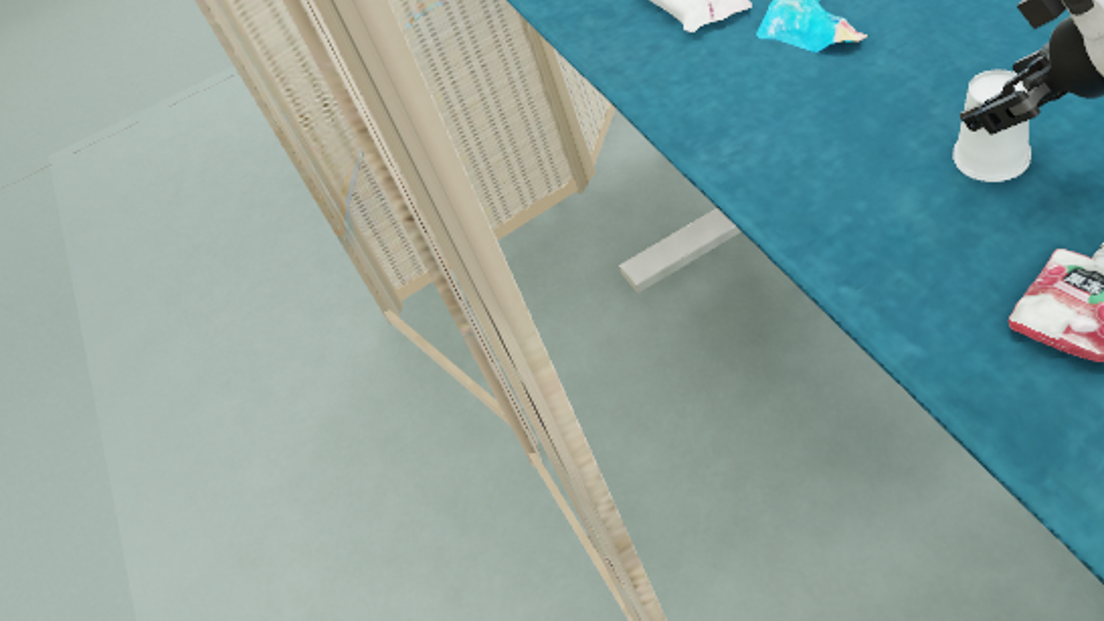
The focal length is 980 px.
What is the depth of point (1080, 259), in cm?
89.0
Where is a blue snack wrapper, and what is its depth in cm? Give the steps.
Location: (791, 11)
Edges: (768, 11), (864, 36)
Apparent size = sqrt((864 - 768)**2 + (36 - 11)**2) = 99 px
Real size ~ 12.9 cm
Distance = focal length * real size / apparent size = 980 * 12.9 / 99 = 127.7 cm
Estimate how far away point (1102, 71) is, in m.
0.79
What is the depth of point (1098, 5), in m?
0.77
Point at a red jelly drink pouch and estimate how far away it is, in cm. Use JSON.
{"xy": [1076, 314], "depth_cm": 83.2}
